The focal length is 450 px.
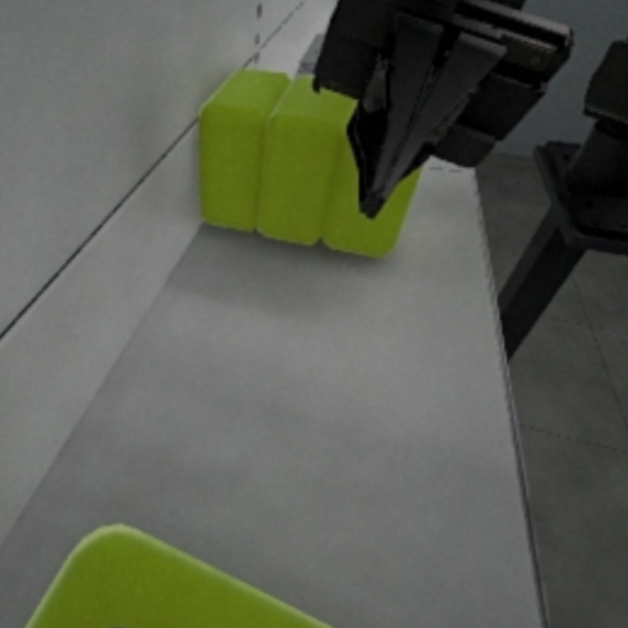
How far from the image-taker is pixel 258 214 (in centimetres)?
43.4

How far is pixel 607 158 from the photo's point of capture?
53.8 cm

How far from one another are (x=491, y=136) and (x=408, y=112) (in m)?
0.07

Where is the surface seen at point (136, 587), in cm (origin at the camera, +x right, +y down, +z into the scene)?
(-5.1, 7.4, 12.1)

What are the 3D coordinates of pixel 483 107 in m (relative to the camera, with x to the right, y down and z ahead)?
(0.075, -0.103, 0.239)

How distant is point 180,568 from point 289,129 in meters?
0.33

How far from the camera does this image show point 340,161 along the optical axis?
0.39 m

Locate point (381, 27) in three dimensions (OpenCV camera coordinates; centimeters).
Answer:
(2.6, -13.1, 20.8)

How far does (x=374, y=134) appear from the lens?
242 millimetres

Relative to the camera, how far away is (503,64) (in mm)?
234

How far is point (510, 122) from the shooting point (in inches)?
9.59

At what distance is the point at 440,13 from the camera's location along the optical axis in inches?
7.98

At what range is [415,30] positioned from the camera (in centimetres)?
19.8

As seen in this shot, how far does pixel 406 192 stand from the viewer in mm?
402
